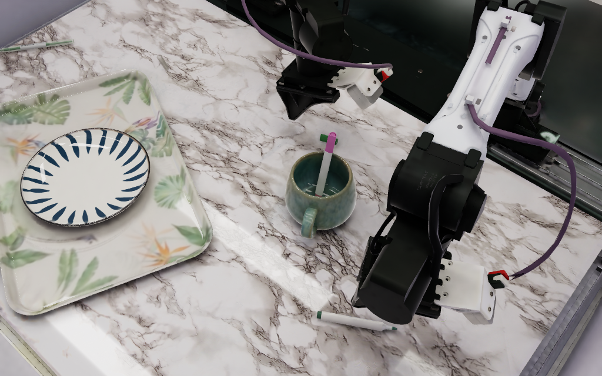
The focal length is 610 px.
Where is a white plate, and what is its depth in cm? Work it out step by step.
Position in the image: (111, 180)
Edge pixels: (21, 195), (149, 159)
Size in pixels = sqrt((149 - 21)^2 + (195 - 159)^2) = 133 px
Physical size: about 20.6 cm
Distance = focal length * physical size / size in pixels = 610 * 20.6 / 133 = 94.5 cm
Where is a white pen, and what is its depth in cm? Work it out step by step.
Position in the image: (330, 315)
Edge pixels: (316, 314), (397, 329)
Size in pixels = sqrt((397 - 316)^2 + (329 - 314)^2) = 82 px
Physical size: about 11.3 cm
Distance = focal length * physical size / size in pixels = 610 * 11.3 / 82 = 84.1 cm
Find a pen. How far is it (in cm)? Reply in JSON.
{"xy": [24, 47], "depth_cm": 121.8}
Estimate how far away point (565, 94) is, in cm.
113.8
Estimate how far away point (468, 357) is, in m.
0.830
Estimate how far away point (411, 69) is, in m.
1.181
